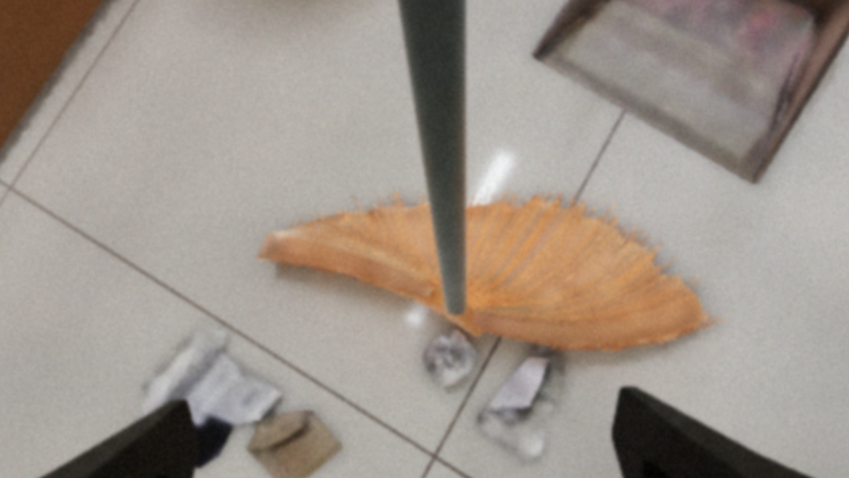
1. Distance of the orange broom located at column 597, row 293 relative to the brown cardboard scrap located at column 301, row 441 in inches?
13.0 inches.
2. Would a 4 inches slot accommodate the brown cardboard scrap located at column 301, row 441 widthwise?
Yes.
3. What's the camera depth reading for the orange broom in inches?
20.5 inches.
